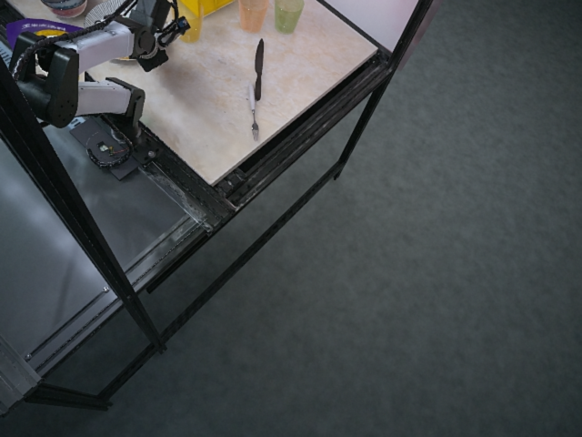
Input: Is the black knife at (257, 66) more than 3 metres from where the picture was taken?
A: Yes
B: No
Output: B: No
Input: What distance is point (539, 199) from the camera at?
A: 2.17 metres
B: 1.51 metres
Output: A: 2.17 metres
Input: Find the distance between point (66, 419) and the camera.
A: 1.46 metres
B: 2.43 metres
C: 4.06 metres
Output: A: 1.46 metres
